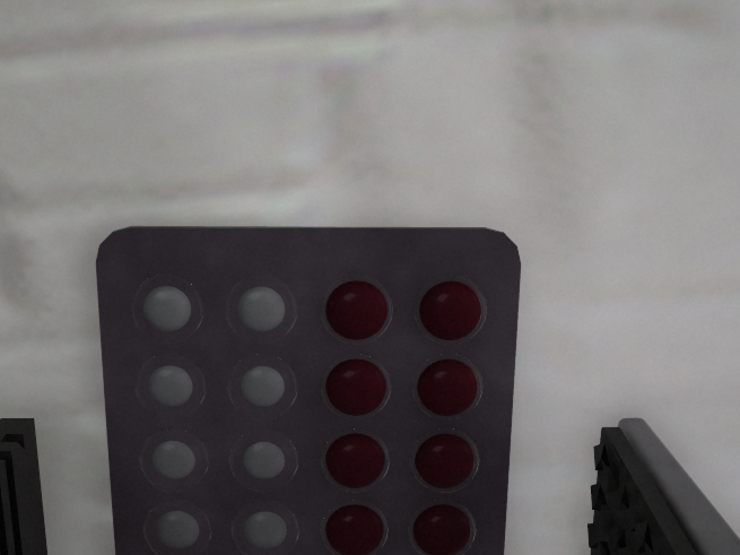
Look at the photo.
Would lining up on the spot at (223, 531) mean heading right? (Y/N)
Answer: N
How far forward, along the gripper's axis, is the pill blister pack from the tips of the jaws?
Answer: 0.5cm
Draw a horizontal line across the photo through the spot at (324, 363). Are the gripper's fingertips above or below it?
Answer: below
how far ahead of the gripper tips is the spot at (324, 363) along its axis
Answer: 0.6cm
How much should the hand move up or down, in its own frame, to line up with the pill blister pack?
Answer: up: 0.9cm
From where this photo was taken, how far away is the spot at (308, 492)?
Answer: 12.1cm
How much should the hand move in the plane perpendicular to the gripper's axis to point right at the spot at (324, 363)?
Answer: right: 0.2cm / up: 1.7cm
